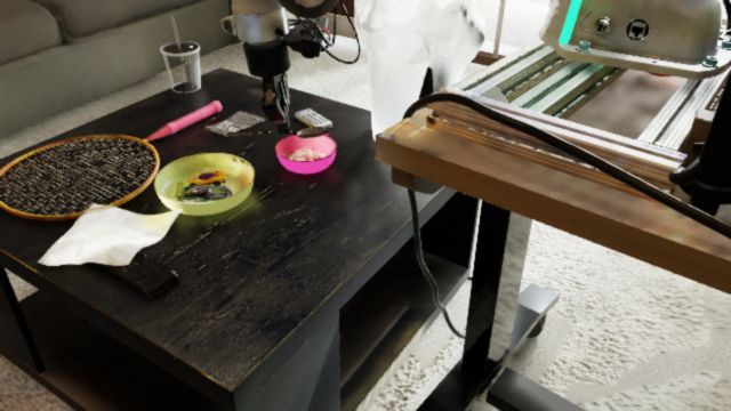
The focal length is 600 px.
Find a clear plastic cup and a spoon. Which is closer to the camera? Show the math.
Clear plastic cup: at (185, 69), depth ≈ 148.0 cm
Spoon: at (304, 134), depth ≈ 113.6 cm
Comparison: 113.6 < 148.0
Closer: spoon
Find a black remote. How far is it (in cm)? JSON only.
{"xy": [135, 277], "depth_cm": 89.8}
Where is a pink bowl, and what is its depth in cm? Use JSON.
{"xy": [289, 144], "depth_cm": 124.5}
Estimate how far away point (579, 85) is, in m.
0.681
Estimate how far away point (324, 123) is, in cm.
136.0
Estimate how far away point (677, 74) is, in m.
0.650
